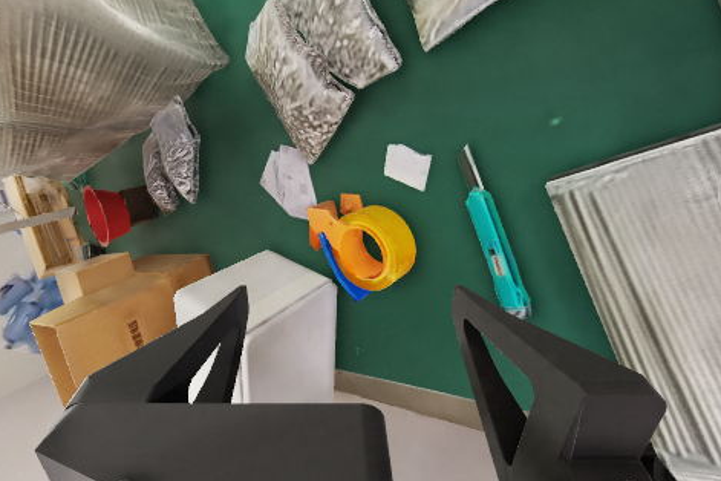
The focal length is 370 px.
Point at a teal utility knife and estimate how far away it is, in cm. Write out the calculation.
Pixel: (502, 273)
Opposite edges: (460, 153), (516, 306)
Apparent size = sqrt((516 - 460)^2 + (306 - 153)^2) = 163 px
Physical size: about 17.7 cm
Depth = focal length * physical size / apparent size = 370 * 17.7 / 163 = 40.2 cm
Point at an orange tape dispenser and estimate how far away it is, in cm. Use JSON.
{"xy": [398, 247], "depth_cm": 45.6}
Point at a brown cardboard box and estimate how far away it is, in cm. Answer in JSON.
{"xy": [109, 267], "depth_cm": 86.1}
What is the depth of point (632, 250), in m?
0.318
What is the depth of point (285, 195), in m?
0.632
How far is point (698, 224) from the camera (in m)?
0.287
